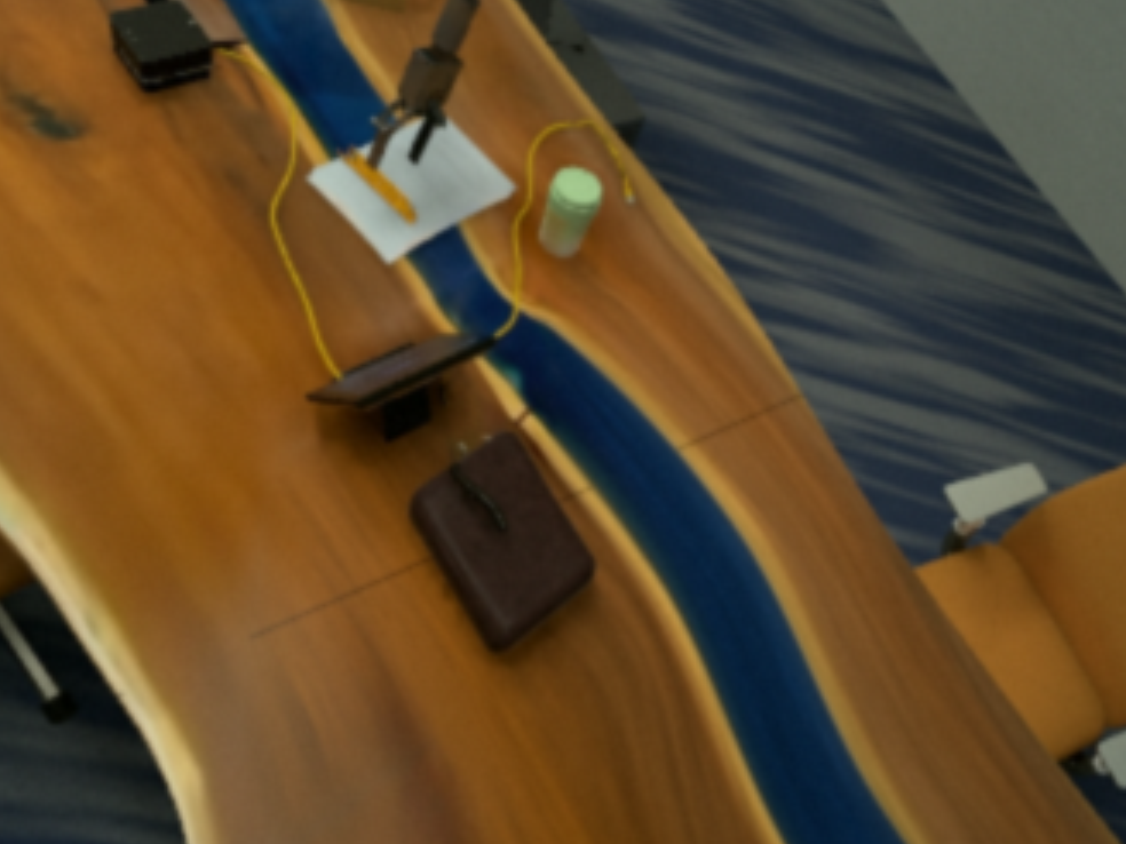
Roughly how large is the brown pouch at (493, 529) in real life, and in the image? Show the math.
Physical size ~ 26.7 cm
Edge pixels: (453, 463), (548, 617)
Size in the image = sqrt((548 - 453)**2 + (617 - 463)**2) = 181 px
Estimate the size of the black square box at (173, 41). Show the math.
Physical size ~ 15.5 cm
Edge pixels: (116, 56), (205, 34)
Size in the image = sqrt((205 - 116)**2 + (56 - 34)**2) = 92 px
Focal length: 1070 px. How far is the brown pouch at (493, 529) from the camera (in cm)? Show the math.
Distance = focal length * physical size / size in the image = 1070 * 26.7 / 181 = 157.8 cm
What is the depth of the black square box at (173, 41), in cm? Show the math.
Distance = focal length * physical size / size in the image = 1070 * 15.5 / 92 = 180.3 cm
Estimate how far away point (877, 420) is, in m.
2.959
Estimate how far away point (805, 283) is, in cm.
310.6
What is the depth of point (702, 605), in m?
1.716
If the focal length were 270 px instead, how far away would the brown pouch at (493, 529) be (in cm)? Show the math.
Distance = focal length * physical size / size in the image = 270 * 26.7 / 181 = 39.8 cm
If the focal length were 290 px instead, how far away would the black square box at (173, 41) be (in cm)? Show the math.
Distance = focal length * physical size / size in the image = 290 * 15.5 / 92 = 48.9 cm
